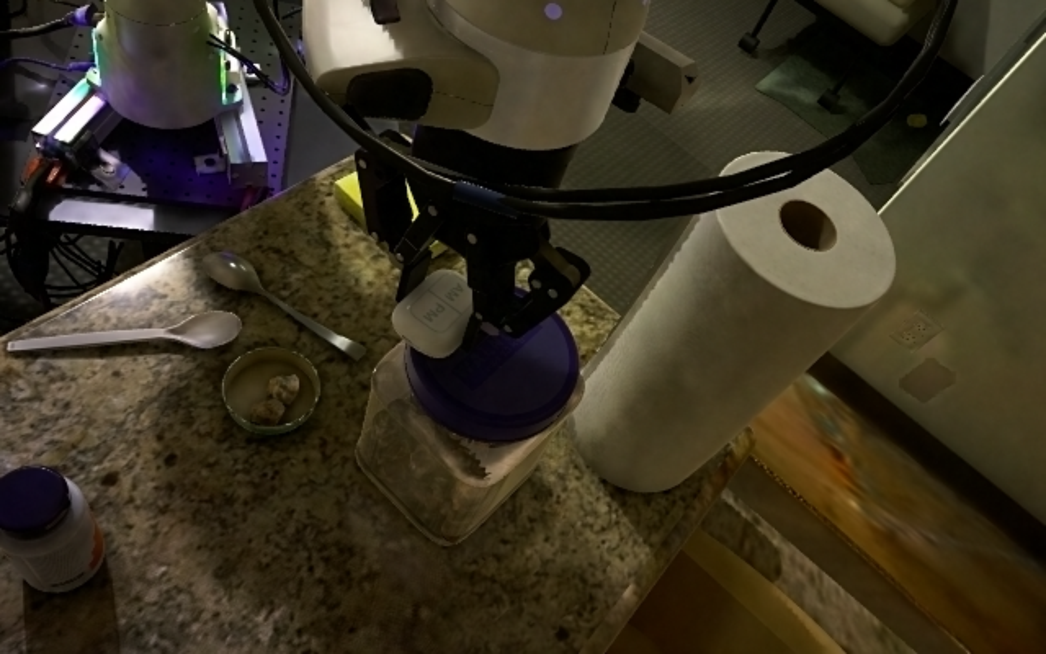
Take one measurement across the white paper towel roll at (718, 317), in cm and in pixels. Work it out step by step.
True size ≈ 30.2 cm
Edges: (578, 451), (854, 189)
Apparent size = √((854 − 578)² + (451 − 189)²) = 381 px
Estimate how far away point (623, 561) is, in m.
0.630
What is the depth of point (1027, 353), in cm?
173.3
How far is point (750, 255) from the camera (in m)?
0.457
